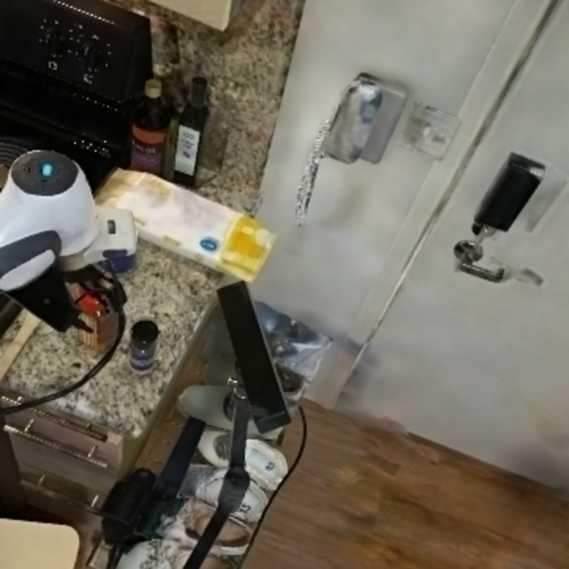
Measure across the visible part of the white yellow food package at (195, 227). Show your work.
Actual size ~ 35.2 cm
Edge pixels: (102, 187), (265, 258)
Size in pixels = sqrt((265 - 102)**2 + (258 - 187)**2) = 178 px
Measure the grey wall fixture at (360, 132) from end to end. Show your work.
Actual size ~ 18.0 cm
Edge pixels: (348, 164), (382, 79)
Size in pixels = sqrt((382 - 348)**2 + (164 - 79)**2) = 92 px
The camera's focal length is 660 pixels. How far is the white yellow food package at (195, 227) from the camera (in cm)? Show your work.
Depth = focal length * actual size / size in pixels = 660 * 35.2 / 178 = 130.5 cm
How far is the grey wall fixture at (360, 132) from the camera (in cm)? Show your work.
Depth = focal length * actual size / size in pixels = 660 * 18.0 / 92 = 129.1 cm
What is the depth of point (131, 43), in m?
1.21
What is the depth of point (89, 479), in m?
1.39
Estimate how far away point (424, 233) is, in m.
1.46
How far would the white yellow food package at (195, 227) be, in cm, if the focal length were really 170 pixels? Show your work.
Depth = focal length * actual size / size in pixels = 170 * 35.2 / 178 = 33.6 cm
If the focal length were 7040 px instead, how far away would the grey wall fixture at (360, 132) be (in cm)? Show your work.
Depth = focal length * actual size / size in pixels = 7040 * 18.0 / 92 = 1377.4 cm
